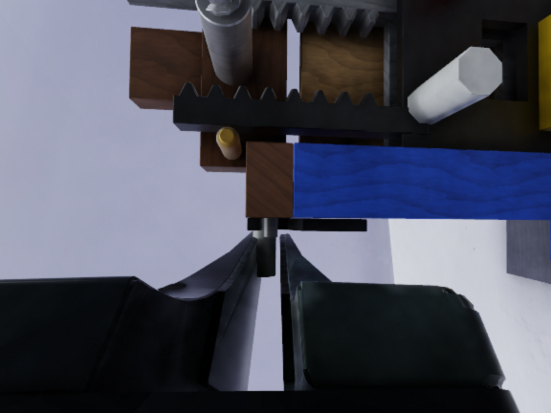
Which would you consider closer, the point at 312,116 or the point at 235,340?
the point at 235,340

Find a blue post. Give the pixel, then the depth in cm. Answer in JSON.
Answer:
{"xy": [417, 179], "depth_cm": 10.2}

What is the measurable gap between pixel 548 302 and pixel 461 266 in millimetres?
91

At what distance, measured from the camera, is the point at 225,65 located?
10.6cm

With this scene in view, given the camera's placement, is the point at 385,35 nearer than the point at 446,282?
Yes

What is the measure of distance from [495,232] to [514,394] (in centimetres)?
13.2

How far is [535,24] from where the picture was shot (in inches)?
4.43

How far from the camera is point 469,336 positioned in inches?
1.10

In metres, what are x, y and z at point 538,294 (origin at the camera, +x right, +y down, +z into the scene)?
(0.198, 0.067, 0.209)

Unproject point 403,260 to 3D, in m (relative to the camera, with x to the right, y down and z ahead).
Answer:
(0.186, 0.078, 0.412)

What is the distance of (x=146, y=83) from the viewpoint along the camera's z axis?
0.400ft

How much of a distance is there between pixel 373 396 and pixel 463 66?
0.092m

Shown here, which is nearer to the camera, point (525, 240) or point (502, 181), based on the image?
point (502, 181)

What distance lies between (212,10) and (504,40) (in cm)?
12.8

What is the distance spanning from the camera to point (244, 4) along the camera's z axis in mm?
84

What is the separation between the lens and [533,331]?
0.213 metres

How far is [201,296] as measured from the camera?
6.0cm

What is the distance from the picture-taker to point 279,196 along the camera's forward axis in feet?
0.322
